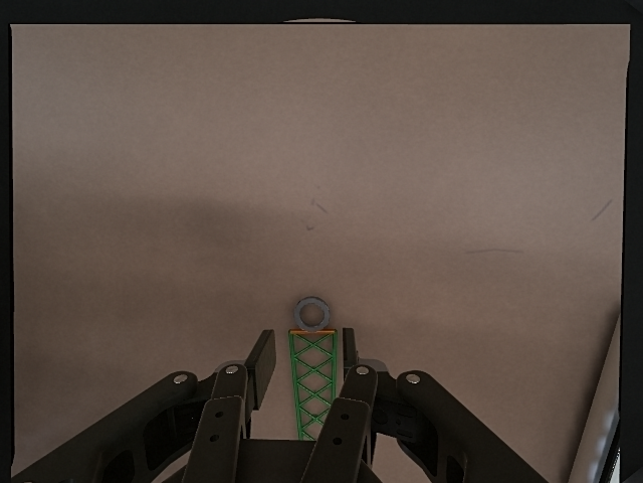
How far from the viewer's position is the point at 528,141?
0.198m

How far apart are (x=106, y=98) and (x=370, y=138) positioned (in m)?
0.187

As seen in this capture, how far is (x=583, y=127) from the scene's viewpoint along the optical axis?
195mm

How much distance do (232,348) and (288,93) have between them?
7.63 inches

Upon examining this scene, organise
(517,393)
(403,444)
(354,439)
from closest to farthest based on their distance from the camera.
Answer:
(354,439) < (403,444) < (517,393)

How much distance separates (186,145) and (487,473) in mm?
231

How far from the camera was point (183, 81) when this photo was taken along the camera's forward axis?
0.203m

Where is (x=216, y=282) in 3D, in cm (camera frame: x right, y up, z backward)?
(-8.0, -3.1, -22.4)

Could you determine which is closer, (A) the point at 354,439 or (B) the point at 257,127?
(A) the point at 354,439

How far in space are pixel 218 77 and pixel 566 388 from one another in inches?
13.40

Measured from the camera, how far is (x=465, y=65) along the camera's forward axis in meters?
0.193

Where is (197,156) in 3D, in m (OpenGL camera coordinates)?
(-0.089, 0.061, -0.210)

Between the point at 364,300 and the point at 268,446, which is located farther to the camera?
the point at 364,300

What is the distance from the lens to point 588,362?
219 mm

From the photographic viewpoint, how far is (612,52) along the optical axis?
0.615ft

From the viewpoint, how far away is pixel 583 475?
21.6 centimetres

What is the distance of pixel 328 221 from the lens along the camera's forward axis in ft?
0.697

